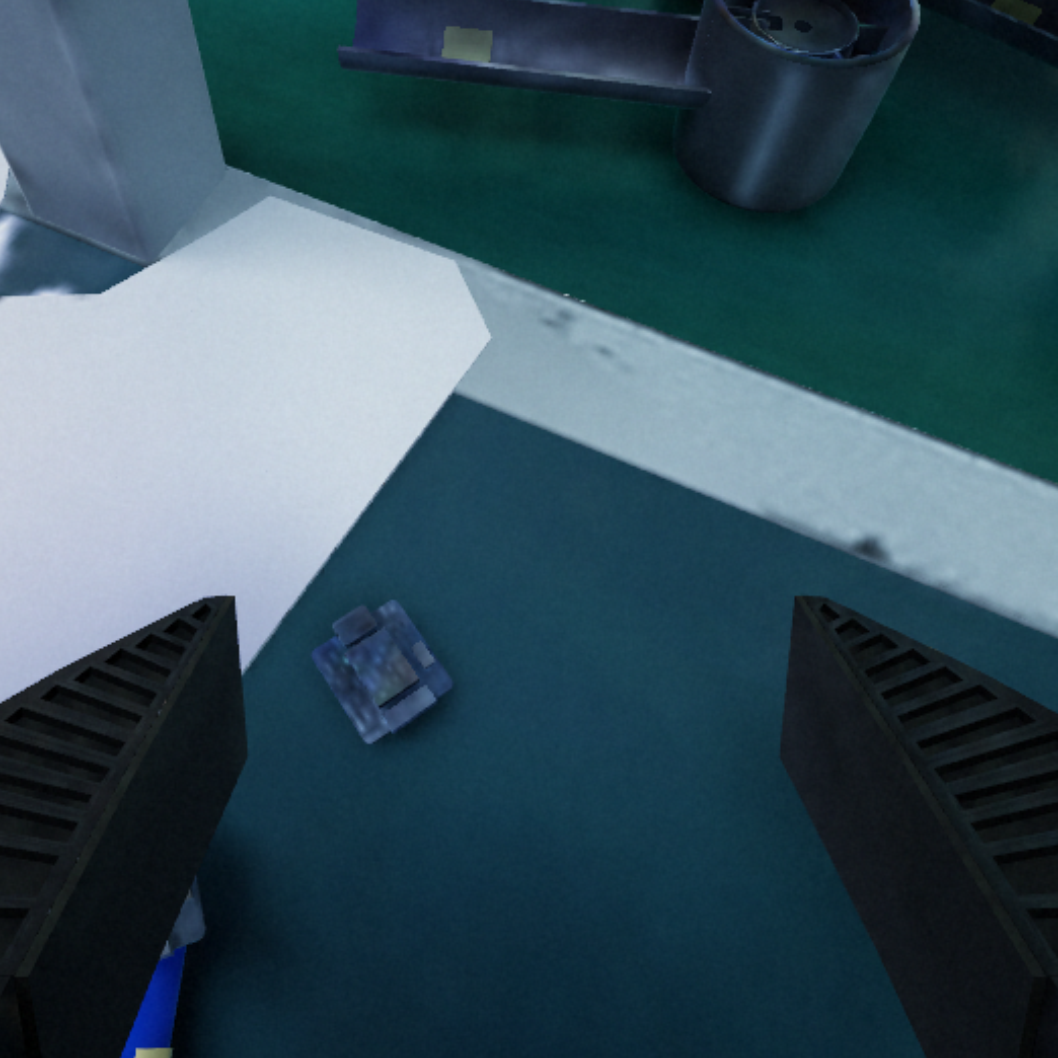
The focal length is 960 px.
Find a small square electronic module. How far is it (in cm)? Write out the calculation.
Position in the image: (371, 647)
Endpoints: (344, 615), (414, 719)
Apparent size = √((414 − 344)² + (719 − 615)²) = 125 px
Real size ≈ 2.9 cm
Distance from the camera = focal length × real size ÷ apparent size = 960 × 2.9 ÷ 125 = 22.3 cm
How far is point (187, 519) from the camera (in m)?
0.24
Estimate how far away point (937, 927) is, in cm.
9.5
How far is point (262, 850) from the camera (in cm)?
20.7
